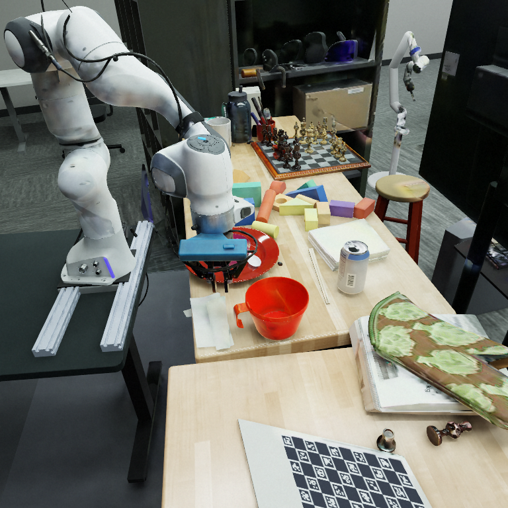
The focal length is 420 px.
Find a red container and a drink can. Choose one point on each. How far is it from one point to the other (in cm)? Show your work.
Red container: at (290, 302), depth ~ 94.3 cm
Drink can: at (349, 271), depth ~ 96.0 cm
Gap in the image plane ~ 15.3 cm
Depth gap = 96.0 - 94.3 = 1.7 cm
Total distance = sqrt(gap in the image plane**2 + depth gap**2) = sqrt(15.3**2 + 1.7**2) = 15.4 cm
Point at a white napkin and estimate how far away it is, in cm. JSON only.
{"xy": [212, 321], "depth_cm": 92.9}
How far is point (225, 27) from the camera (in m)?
2.158
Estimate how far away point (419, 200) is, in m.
1.891
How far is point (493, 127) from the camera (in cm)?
126.8
